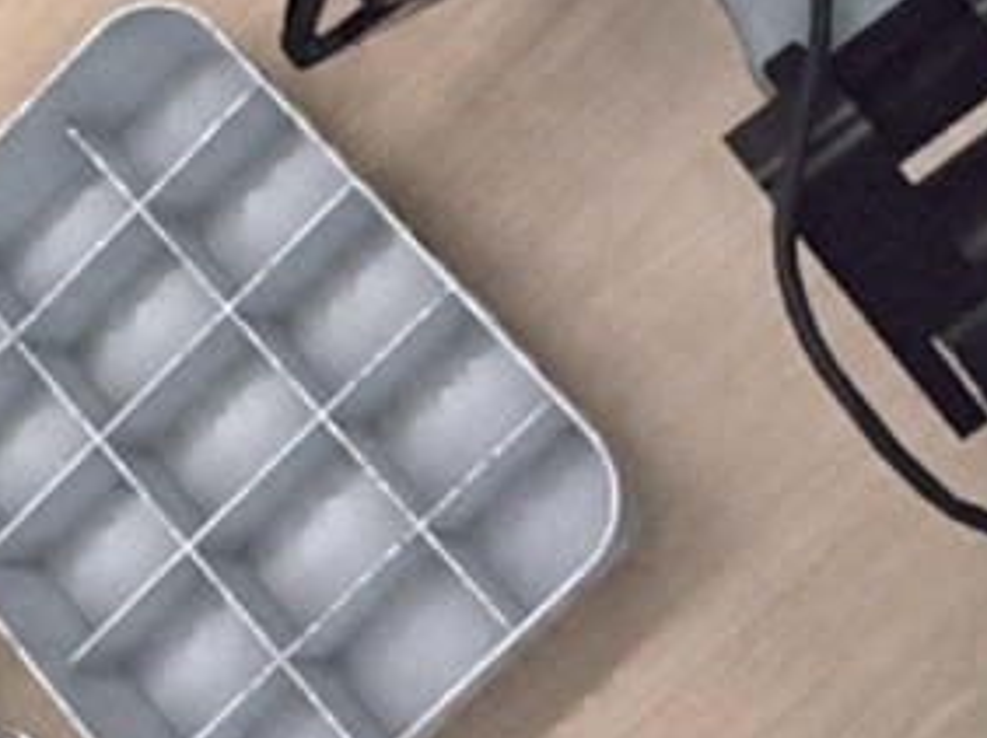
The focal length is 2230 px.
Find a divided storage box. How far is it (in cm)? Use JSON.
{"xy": [229, 463], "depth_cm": 97.6}
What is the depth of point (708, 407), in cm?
90.9
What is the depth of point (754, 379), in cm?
90.4
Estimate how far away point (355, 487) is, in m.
0.954
